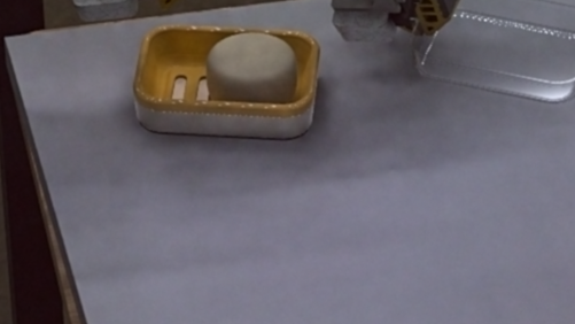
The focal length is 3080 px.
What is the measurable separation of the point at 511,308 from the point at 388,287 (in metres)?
0.09

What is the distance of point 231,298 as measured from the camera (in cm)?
209.5

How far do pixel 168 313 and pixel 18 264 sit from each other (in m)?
0.61

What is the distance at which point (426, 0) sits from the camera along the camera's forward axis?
226.2 centimetres

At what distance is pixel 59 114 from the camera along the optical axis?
7.385 ft

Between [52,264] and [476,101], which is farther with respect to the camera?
[52,264]

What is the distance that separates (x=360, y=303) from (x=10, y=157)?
0.59 metres

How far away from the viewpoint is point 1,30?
2513 mm

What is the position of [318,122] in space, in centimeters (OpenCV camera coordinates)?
(2.3, -2.9, 224.3)

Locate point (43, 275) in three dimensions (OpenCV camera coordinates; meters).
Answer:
(-0.213, 0.099, 2.686)

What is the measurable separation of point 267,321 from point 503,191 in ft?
0.70

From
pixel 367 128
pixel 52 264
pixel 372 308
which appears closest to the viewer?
pixel 372 308

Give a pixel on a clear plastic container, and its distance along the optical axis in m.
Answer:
(487,23), 2.324 m

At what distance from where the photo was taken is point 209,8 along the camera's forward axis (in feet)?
11.06

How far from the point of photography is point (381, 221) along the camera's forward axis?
2.16m

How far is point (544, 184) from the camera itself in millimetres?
2188

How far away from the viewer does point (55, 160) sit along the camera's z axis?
2210 millimetres

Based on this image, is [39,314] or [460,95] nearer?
[460,95]
